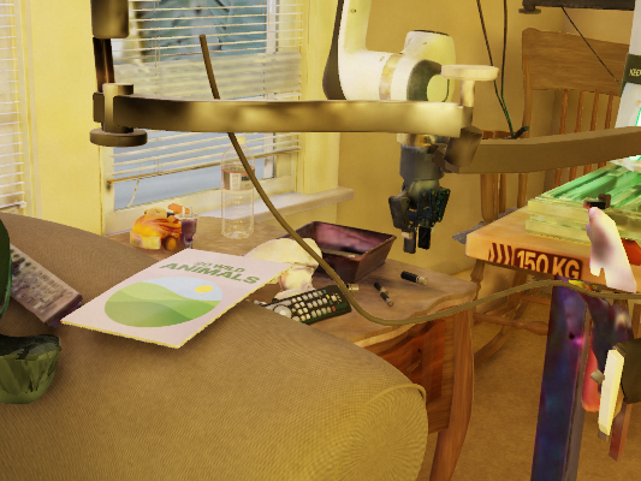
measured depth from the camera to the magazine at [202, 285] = 106 centimeters
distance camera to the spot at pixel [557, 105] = 315 centimeters
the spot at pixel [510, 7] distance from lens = 283 centimeters
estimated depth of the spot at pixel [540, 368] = 268 centimeters
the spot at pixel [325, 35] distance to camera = 222 centimeters
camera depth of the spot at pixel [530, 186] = 318 centimeters
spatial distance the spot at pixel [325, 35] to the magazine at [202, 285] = 129 centimeters
